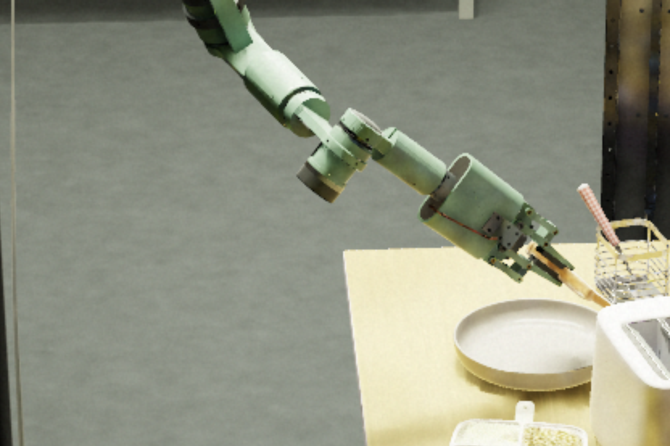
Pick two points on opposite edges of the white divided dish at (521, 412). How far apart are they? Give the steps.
Real size ~ 16.7 cm
Edge pixels: (449, 445), (587, 445)
Size in the image = 587 - 449 = 138 px
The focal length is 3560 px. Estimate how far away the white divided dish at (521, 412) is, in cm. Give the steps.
Distance from the camera = focal length * real size / size in the image = 3560 * 16.7 / 138 = 430.8 cm
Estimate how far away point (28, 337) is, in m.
6.196
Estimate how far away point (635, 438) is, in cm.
417.1
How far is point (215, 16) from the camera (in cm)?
439.8
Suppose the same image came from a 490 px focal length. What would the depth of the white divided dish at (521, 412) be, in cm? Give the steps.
Distance from the camera = focal length * real size / size in the image = 490 * 16.7 / 138 = 59.3 cm
